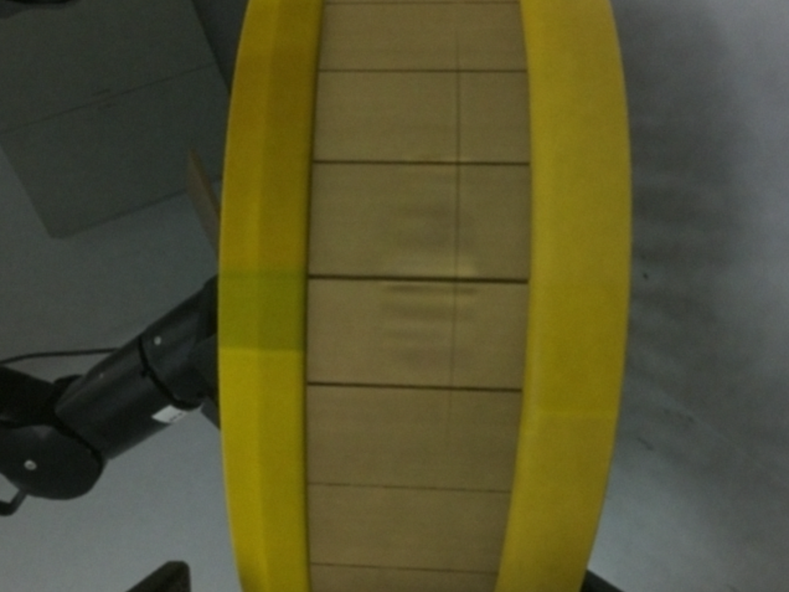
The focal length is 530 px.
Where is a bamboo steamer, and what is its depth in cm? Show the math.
Location: (441, 359)
Opposite edges: (218, 320), (627, 320)
Size in the image = 627 - 218 = 409 px
Physical size ≈ 6.5 cm
Depth = focal length · physical size / size in the image = 530 · 6.5 / 409 = 8.4 cm
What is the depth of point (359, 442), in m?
0.09
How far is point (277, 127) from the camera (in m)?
0.09
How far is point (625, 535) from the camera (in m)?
0.27
